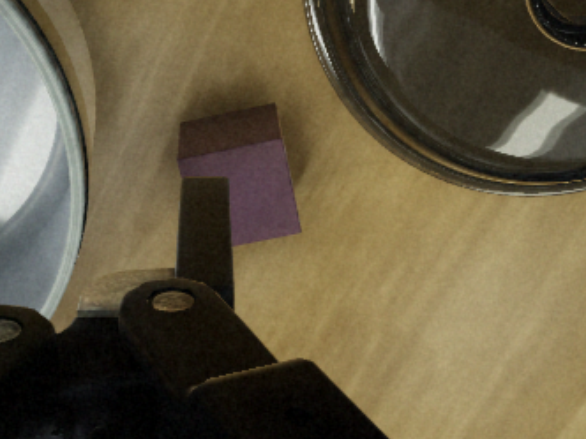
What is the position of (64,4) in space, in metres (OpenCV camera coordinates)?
(-0.052, -0.049, 0.242)

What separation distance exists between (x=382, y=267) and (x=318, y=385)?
0.660 ft

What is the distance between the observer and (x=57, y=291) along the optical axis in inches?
8.74

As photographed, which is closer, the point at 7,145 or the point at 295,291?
the point at 7,145

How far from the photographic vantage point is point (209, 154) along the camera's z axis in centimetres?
25.0

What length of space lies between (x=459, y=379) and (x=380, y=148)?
77mm

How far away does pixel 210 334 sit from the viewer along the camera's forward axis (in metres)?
0.111

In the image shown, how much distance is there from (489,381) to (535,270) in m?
0.037

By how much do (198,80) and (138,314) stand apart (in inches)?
6.37

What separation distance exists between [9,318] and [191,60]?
162 mm

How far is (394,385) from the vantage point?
31.3 centimetres

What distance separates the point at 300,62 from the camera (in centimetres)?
27.0

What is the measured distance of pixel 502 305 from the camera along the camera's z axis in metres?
0.304

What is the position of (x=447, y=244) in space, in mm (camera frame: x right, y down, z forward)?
(42, 7, 295)

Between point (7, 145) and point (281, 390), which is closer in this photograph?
point (281, 390)

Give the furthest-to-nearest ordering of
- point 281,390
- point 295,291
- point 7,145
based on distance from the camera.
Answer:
point 295,291, point 7,145, point 281,390

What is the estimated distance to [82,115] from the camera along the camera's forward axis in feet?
0.712

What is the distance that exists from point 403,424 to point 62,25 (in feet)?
0.522

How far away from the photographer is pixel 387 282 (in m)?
0.299

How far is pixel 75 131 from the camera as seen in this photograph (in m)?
0.208

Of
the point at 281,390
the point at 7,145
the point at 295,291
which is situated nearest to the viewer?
the point at 281,390

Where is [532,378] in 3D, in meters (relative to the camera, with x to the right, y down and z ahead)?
(0.069, 0.046, 0.315)
